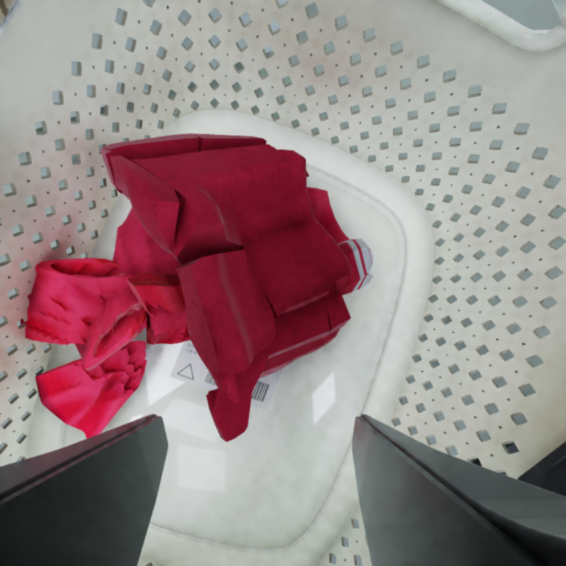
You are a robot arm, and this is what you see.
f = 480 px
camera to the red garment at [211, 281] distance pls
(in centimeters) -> Depth: 16.9 centimeters.
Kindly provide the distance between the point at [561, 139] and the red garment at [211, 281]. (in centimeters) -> Straight line: 15.3 centimeters.
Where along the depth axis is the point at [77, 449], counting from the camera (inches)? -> Around 2.9 inches.
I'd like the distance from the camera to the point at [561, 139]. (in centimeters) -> 19.4 centimeters from the camera.
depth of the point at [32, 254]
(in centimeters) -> About 20.4 centimeters from the camera.
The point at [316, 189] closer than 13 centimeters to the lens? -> no
